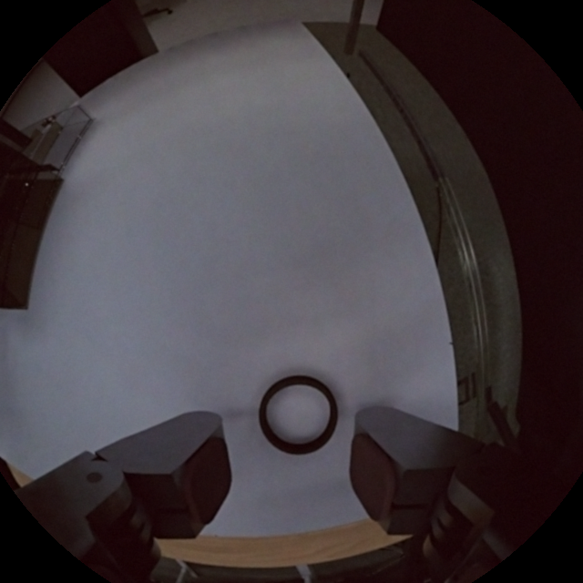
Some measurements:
Say the depth of point (366, 259). Measure in inches. Round it. Reply in plain English.

5 in from the camera.

Tell me the distance from the viewpoint to the dark ring at (303, 448). Measure in inches. Round it. Reply in plain English.

It's about 4 in away.

Please tell me the depth of point (70, 282) as seen from the camera. Measure in inches. Round it. Reply in plain English.

5 in or so.

By how much does the camera's distance to point (444, 114) exceed its distance to point (347, 304) in inches? Round it. Reply in plain English.

About 25 in.

